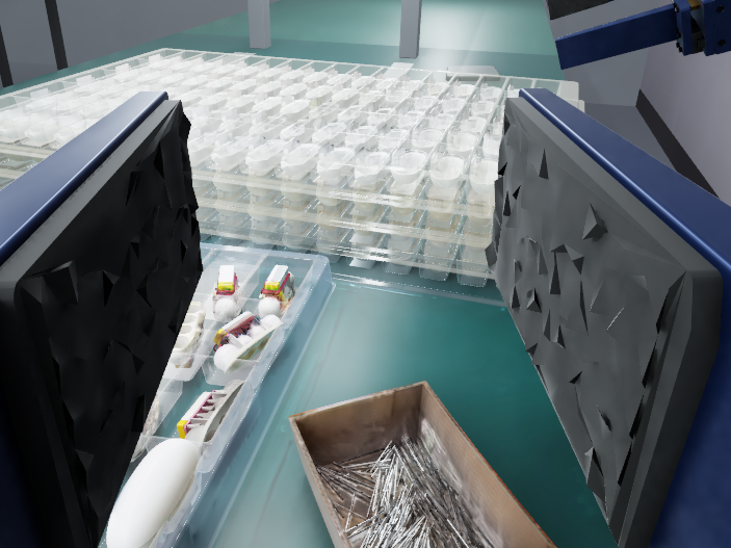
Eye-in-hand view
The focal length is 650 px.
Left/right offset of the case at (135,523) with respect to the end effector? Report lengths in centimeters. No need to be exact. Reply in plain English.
Estimate: 8 cm left.
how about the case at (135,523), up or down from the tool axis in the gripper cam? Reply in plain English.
Down, in the camera frame.
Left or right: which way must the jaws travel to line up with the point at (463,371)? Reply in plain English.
The answer is right.
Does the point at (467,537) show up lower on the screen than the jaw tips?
Yes.
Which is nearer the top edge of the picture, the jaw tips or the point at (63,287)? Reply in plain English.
The jaw tips are nearer the top of the picture than the point at (63,287).
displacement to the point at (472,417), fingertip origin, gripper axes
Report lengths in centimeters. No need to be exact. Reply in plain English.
It needs 8 cm right, 22 cm down and 21 cm forward.
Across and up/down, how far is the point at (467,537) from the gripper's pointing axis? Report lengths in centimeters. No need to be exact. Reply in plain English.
The sideways and vertical offset from the gripper's axis to the point at (467,537) is 6 cm right and 22 cm down.
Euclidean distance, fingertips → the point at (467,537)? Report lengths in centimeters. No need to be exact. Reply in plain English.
It measures 26 cm.
